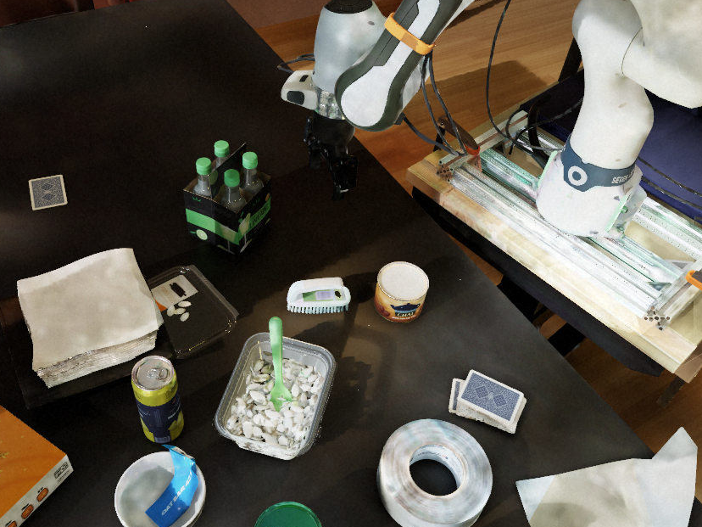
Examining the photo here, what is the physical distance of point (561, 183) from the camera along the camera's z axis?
1.211 m

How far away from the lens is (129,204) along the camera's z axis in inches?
51.95

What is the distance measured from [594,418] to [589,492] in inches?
5.00

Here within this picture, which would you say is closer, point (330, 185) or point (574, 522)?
point (574, 522)

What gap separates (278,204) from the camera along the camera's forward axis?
53.39 inches

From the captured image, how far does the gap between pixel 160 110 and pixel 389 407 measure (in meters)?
0.861

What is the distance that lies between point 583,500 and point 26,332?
86.2cm

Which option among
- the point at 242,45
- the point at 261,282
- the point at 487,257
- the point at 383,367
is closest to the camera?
the point at 383,367

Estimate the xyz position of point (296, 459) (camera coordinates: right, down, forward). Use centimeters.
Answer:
(-7.9, 28.2, 100.5)

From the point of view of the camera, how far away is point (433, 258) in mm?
1298

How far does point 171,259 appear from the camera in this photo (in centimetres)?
123.7

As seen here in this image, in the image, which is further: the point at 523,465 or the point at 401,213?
the point at 401,213

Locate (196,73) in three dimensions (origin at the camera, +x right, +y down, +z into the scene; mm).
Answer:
(-366, -449, 1631)

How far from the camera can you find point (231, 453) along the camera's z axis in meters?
1.001

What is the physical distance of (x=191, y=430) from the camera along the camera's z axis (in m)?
1.018

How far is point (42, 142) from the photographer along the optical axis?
141.5 cm

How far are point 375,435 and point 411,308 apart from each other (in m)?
0.227
